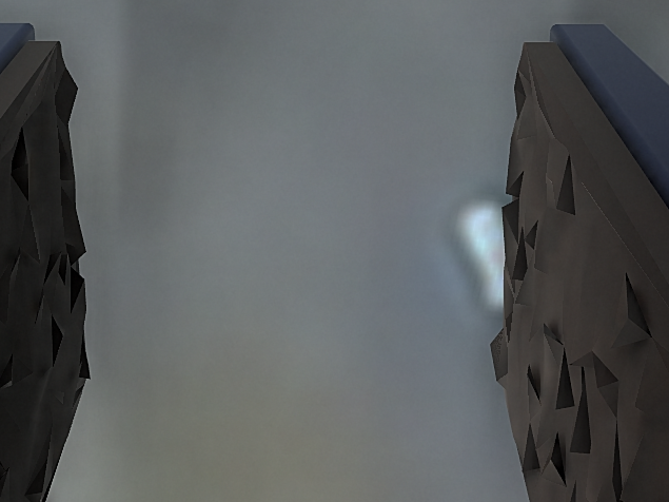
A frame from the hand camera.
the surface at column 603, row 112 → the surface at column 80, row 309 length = 3.9 cm
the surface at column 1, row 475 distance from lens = 6.8 cm
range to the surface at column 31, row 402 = 7.4 cm
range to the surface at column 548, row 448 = 7.4 cm
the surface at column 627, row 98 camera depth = 6.9 cm
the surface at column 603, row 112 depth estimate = 7.0 cm
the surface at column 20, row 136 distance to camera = 7.1 cm
